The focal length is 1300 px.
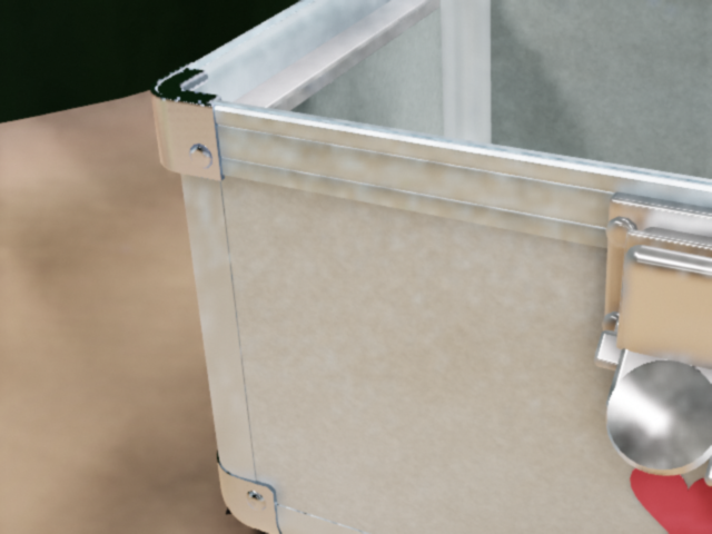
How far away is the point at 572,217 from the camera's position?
9.53 inches

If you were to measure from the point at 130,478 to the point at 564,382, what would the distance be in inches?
5.86

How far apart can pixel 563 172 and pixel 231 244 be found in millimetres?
85

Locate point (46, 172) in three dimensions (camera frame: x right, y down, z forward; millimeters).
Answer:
(-134, -41, 560)

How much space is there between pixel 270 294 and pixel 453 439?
52mm

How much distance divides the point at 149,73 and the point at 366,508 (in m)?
0.39

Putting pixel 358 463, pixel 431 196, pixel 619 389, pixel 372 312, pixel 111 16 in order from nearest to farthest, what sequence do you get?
pixel 619 389 < pixel 431 196 < pixel 372 312 < pixel 358 463 < pixel 111 16

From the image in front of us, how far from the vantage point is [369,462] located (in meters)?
0.30

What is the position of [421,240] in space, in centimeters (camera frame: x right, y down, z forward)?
(1.3, -0.5, 26.4)

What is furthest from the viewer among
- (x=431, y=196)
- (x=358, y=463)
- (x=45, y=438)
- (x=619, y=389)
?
(x=45, y=438)

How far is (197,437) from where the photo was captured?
37.8cm

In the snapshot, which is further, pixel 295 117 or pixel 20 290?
pixel 20 290

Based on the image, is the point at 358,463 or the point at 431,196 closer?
the point at 431,196

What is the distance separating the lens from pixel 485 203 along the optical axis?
0.820 ft

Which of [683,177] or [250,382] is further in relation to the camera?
[250,382]

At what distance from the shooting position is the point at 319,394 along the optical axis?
29.9cm

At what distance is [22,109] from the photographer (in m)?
0.62

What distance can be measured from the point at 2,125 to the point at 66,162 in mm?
64

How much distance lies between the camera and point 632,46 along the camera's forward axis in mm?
386

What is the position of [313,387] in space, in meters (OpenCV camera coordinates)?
(-0.010, 0.028, 0.299)

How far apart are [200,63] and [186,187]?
0.096ft

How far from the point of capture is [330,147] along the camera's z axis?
262 mm

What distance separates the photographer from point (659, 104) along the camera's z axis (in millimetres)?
390
